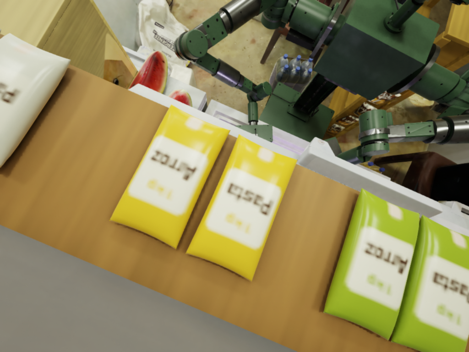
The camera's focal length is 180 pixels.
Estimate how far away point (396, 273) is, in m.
0.27
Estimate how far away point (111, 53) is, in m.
0.63
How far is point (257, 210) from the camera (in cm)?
26.3
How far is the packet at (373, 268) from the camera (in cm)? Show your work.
Real span ≈ 18.4 cm
Edge pixels: (357, 323), (393, 204)
Apparent span = √((393 - 357)² + (323 - 204)²) = 124 px
Depth = focal length · real span / apparent span = 180 · 18.4 / 124 = 26.7 cm
